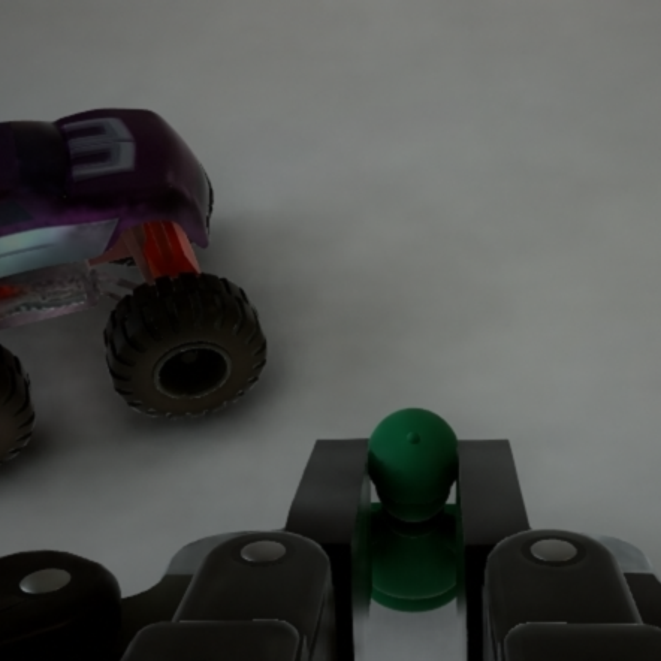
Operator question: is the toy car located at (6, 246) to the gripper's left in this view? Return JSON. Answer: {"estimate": true}
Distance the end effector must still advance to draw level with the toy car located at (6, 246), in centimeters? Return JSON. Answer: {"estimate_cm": 3.6}
